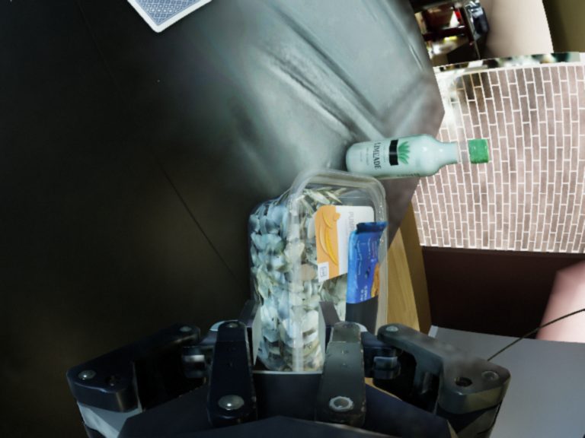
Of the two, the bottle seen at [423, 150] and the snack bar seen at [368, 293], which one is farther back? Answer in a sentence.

The bottle lies farther out.

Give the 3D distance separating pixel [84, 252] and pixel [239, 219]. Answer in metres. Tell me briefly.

0.119m or so.

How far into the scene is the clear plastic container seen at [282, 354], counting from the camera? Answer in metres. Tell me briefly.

0.197m from the camera.

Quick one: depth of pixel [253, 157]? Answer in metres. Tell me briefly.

Depth: 0.236m.

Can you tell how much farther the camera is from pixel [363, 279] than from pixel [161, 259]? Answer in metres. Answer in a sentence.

The gap is 0.039m.

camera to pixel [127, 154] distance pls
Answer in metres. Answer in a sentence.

The depth is 0.158m.

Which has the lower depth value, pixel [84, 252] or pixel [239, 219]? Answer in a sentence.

Pixel [84, 252] is closest.

